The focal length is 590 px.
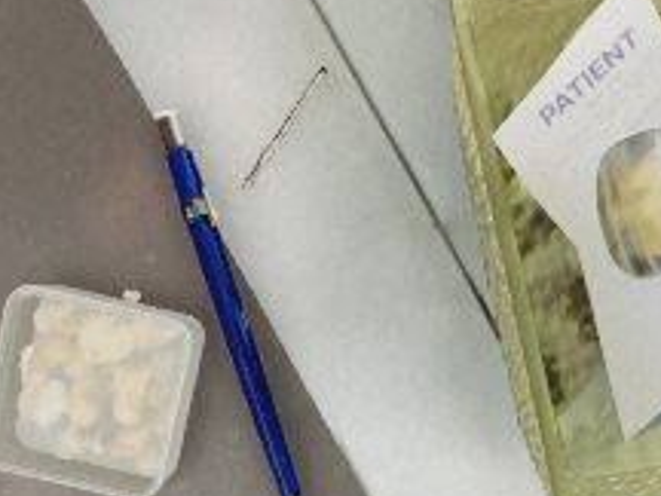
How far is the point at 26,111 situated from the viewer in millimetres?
202

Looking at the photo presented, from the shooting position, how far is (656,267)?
164 millimetres

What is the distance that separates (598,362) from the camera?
0.590 feet

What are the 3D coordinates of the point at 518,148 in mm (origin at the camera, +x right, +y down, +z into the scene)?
(59, -29, 180)

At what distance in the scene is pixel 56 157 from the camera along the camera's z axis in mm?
201

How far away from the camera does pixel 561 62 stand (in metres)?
0.175

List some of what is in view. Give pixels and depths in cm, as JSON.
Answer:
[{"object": "blue mechanical pencil", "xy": [246, 347], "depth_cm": 18.3}, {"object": "green plastic basket", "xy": [530, 332], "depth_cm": 10.4}]

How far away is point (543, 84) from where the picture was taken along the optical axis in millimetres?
176

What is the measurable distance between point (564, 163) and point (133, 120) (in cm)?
13.5

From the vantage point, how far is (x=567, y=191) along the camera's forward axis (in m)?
0.179

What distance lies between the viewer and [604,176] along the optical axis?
166 millimetres

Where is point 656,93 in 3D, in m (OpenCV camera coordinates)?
(0.096, -0.043, 0.170)
